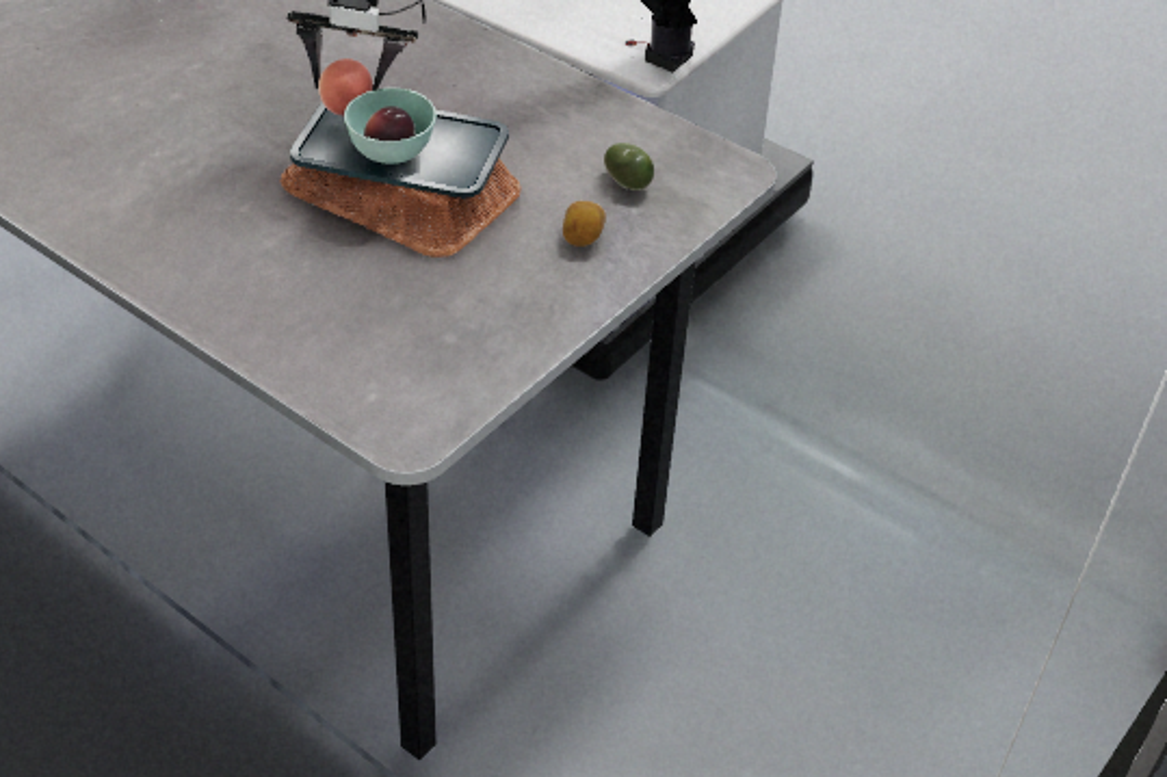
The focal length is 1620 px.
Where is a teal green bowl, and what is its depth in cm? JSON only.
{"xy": [427, 109], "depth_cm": 215.6}
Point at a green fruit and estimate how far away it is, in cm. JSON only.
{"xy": [635, 163], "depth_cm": 218.3}
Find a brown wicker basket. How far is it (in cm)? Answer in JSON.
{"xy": [336, 198], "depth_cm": 218.2}
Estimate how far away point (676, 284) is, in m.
2.360
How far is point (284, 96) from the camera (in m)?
2.383
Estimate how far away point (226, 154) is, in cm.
228.3
